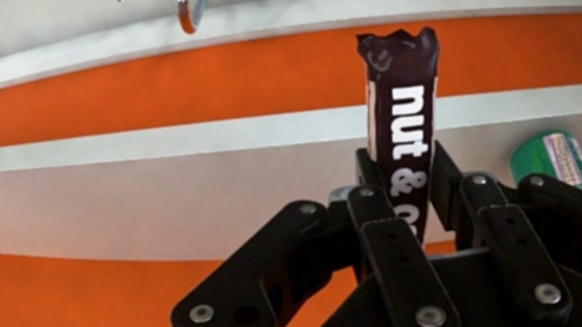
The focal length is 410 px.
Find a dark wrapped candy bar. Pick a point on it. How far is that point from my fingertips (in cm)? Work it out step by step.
Where the fingertips would meet: pixel (397, 164), depth ≈ 16.7 cm
Dark wrapped candy bar: pixel (389, 113), depth ≈ 13.8 cm
Ahead = object depth - fingertip depth = 13.8 - 16.7 = -2.9 cm
Right of the fingertips ≈ -1.0 cm
Down from the fingertips ≈ -2.0 cm
Distance = √(ahead² + right² + down²) = √((-2.9)² + (-1.0)² + (-2.0)²) = 3.7 cm
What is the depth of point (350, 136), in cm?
25.7
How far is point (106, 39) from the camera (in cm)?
75.0
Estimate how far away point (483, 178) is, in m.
0.12
